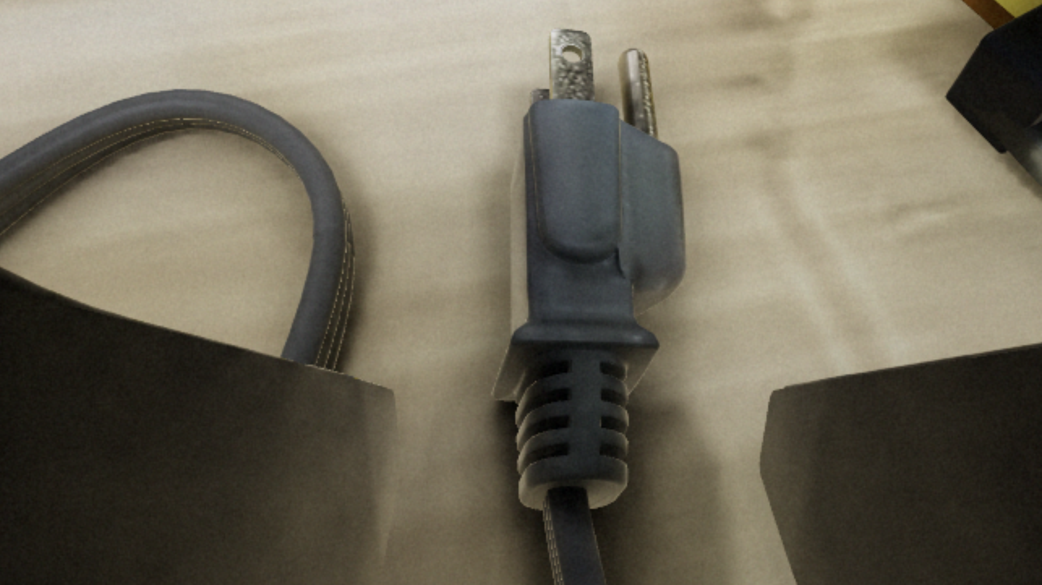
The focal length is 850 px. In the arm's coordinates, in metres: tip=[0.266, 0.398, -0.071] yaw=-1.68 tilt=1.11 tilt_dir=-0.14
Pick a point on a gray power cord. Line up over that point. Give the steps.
Gray power cord: at (21, 188)
Spot straight below the gripper: (568, 475)
Gap right in the image ≈ -0.079 m
Gap up in the image ≈ 0.039 m
Image right, in the arm's axes = (cos(yaw), sin(yaw)) = (cos(-1.68), sin(-1.68)) = (-0.109, -0.994)
Image up, in the arm's axes = (-sin(yaw), cos(yaw)) = (0.994, -0.109)
Move = gap right × image right + gap up × image up = -0.079 × (-0.109, -0.994) + 0.039 × (0.994, -0.109) = (0.047, 0.074) m
Target = tip + move = (0.266, 0.398) + (0.047, 0.074) = (0.313, 0.472) m
Distance to move = √(0.047² + 0.074²) = 0.088 m
Lined up to begin with (within 0.02 m)? 0.088 ≥ 0.02, so no
